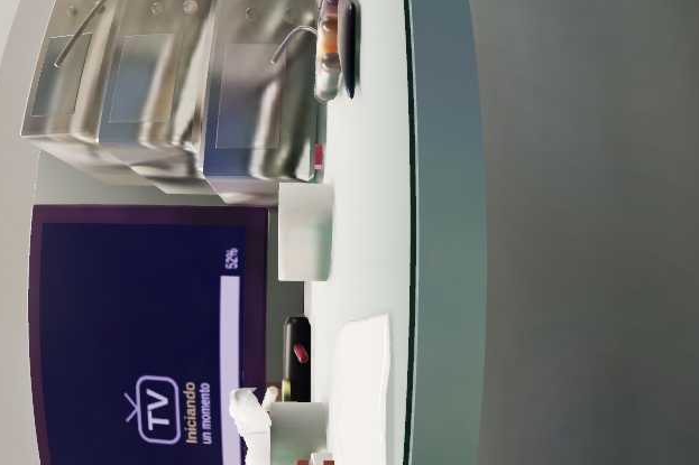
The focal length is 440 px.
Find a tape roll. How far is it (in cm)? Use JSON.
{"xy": [301, 213], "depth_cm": 35.6}
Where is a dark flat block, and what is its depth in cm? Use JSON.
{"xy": [348, 28], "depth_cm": 23.9}
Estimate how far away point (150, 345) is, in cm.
62.3
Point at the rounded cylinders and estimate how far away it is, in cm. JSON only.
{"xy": [323, 87], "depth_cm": 31.7}
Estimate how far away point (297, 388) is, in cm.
55.7
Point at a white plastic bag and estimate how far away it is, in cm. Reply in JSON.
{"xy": [353, 346], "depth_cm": 19.1}
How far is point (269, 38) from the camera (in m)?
0.46
